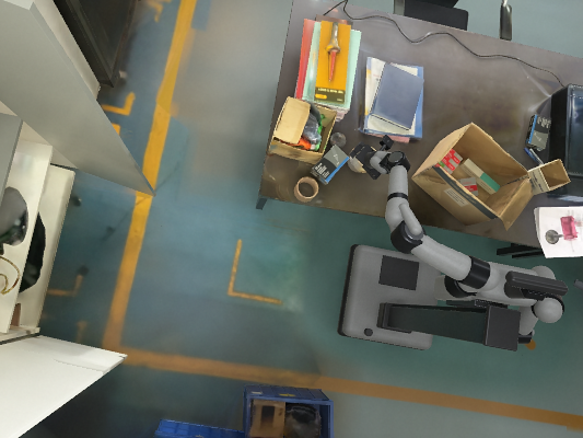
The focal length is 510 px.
### Work out whether pixel 280,18 or the pale green book at 353,65 is the more distant one.
I think pixel 280,18.

### What's the camera depth reading for the brown cardboard box at 492,158? (in meters)
It's 2.02 m away.

### depth from camera for pixel 172,414
(in meters)
That's 2.60 m.

### Let me know the depth of the tan cardboard box at 290,113. (in meters)
Approximately 1.93 m.

### Figure out whether pixel 116,164 or pixel 512,357 is nearer the camera.
Going with pixel 116,164.

### Could you estimate how far the navy blue notebook at 386,103 is from the camera? (in meters)
Somewhere near 2.11 m.

